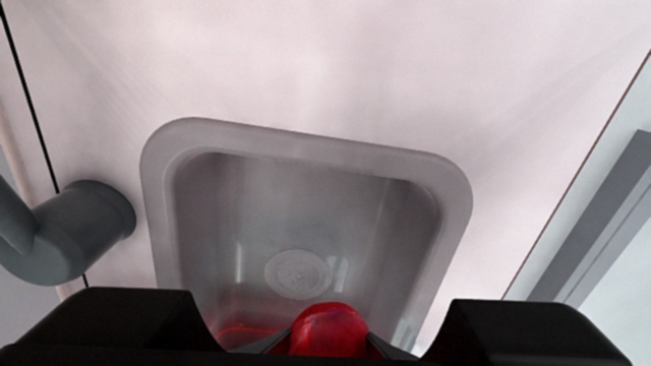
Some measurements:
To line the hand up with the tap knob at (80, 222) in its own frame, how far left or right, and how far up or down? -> Left by 117 millimeters; up by 60 millimeters.
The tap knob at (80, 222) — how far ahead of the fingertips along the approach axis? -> 7 millimeters.
